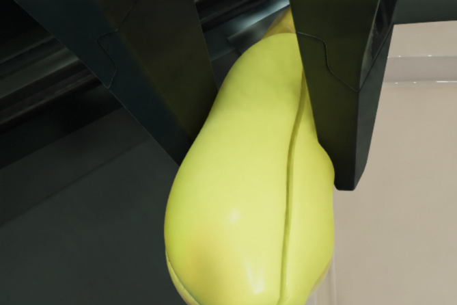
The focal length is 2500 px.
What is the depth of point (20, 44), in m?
0.821
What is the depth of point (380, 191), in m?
0.820
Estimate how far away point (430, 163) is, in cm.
82.8
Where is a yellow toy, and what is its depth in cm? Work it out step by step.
Pixel: (279, 213)
Edges: (177, 173), (334, 173)
Span in pixels = 334 - 177 = 157 px
Actual span ≈ 3.3 cm
Depth = focal length · actual span / span in pixels = 2500 · 3.3 / 157 = 52.5 cm
